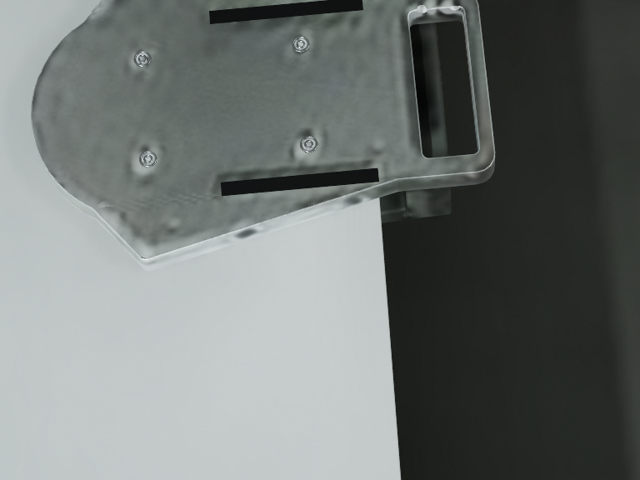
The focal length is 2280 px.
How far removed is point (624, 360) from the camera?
6.647ft

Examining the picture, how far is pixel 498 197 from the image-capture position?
6.841 feet

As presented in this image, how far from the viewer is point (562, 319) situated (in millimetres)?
2042

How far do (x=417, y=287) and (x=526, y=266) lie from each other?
3.94 inches

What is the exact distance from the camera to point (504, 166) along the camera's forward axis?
2095 millimetres

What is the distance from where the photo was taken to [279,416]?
1.35 metres

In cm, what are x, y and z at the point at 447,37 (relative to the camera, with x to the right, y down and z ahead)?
(12.0, -19.0, 214.2)

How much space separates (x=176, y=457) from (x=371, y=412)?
11.7 centimetres

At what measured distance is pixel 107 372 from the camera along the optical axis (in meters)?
1.36

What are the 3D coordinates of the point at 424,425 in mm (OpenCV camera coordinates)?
(92, 164, 2015)

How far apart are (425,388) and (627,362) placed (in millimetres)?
182

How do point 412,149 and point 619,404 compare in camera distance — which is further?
point 619,404

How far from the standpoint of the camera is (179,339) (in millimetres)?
1365

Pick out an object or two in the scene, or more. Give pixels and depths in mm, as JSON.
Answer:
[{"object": "grey metal mounting plate", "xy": [342, 120], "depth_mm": 1386}]

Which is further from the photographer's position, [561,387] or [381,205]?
[561,387]

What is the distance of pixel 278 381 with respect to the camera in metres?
1.35

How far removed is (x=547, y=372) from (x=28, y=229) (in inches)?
29.43

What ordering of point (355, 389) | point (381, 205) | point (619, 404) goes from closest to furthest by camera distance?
1. point (355, 389)
2. point (381, 205)
3. point (619, 404)
